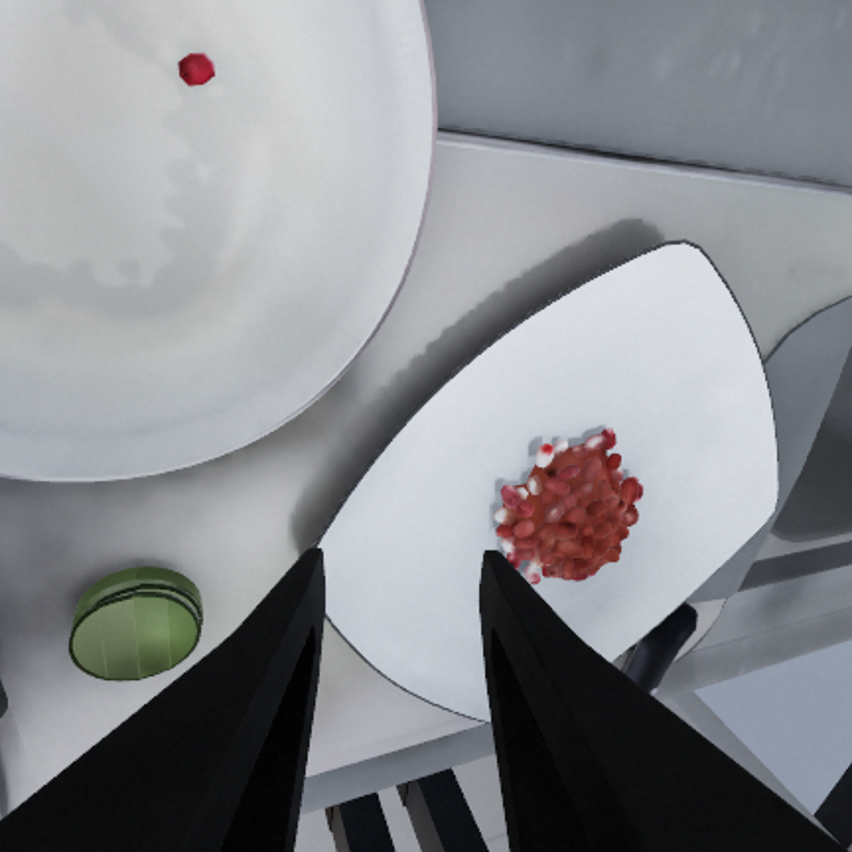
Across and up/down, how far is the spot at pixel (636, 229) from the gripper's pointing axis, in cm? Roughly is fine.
right: 8 cm, up: 5 cm

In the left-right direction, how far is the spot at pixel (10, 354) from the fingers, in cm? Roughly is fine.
left: 9 cm

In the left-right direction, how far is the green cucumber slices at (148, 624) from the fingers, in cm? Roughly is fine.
left: 8 cm

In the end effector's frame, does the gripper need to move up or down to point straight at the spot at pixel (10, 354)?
up

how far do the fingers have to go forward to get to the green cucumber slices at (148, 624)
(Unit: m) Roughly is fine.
0.03 m

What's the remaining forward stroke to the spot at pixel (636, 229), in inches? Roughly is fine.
4 in

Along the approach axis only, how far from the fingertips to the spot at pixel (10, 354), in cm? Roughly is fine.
3 cm

